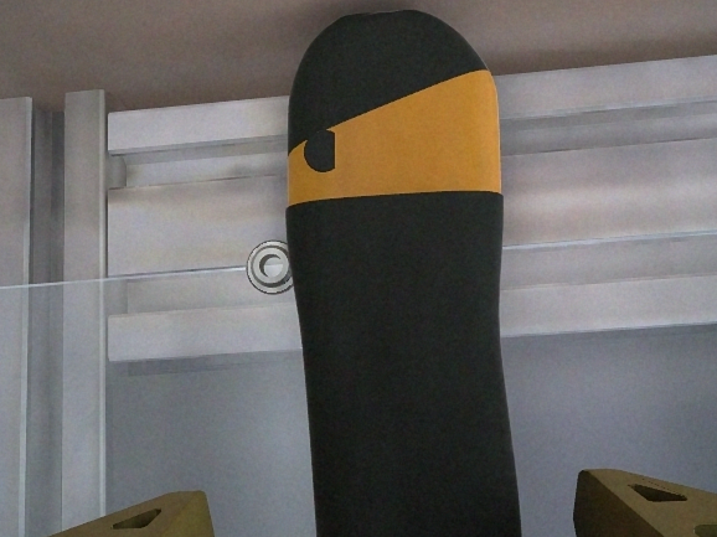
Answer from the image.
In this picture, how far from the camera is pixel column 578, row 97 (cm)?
~12.1 cm.
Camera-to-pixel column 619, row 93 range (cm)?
~12.0 cm.
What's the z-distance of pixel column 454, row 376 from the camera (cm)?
~8.8 cm.
